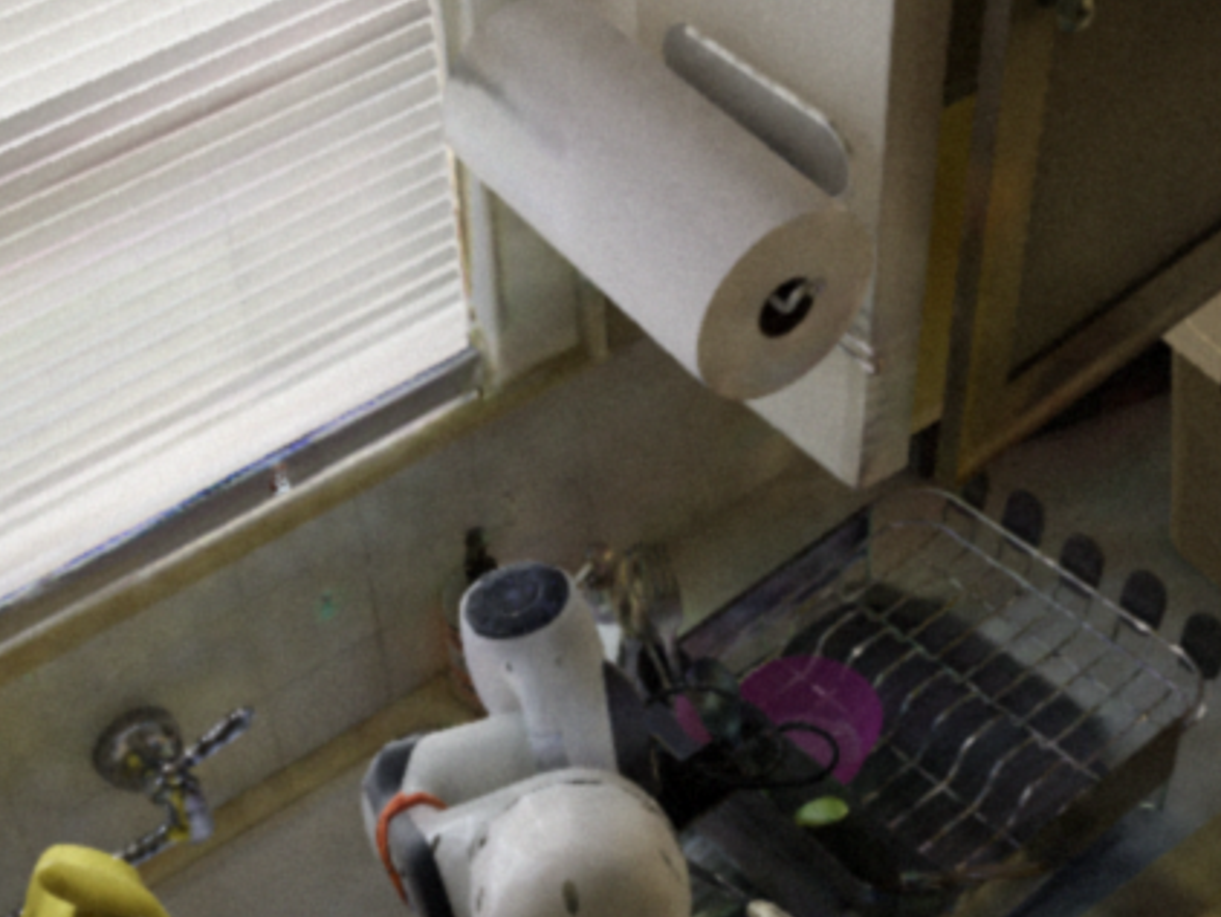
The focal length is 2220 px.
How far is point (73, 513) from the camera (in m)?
1.549
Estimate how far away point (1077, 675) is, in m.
1.773
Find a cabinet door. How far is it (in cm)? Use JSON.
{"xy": [1095, 146], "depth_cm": 142.8}
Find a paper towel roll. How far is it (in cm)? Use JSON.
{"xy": [666, 175], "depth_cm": 130.8}
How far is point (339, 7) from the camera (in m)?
1.436
